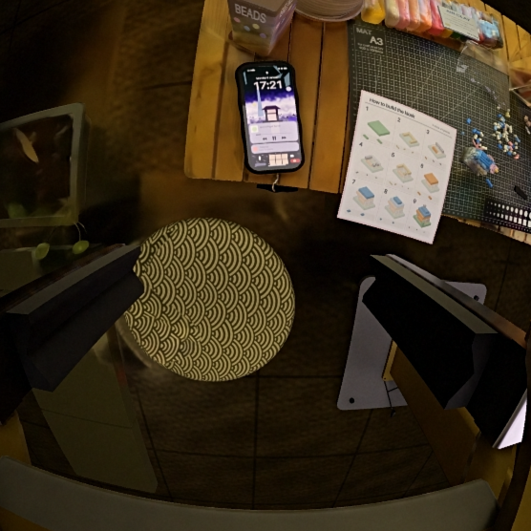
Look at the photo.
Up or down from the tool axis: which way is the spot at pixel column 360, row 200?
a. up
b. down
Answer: a
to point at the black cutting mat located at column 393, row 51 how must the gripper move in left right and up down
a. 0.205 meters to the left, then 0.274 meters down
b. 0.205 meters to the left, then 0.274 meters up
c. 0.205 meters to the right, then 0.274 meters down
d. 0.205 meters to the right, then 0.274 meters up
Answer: d
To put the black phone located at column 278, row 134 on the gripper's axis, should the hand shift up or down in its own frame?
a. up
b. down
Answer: a
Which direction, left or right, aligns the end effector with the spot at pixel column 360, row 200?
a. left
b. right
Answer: b
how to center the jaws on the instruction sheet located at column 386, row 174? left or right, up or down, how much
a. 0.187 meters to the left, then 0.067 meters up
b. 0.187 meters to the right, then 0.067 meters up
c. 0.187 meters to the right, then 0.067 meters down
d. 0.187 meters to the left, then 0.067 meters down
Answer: b
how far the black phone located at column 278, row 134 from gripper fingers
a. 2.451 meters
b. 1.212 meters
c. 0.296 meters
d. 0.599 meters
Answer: c
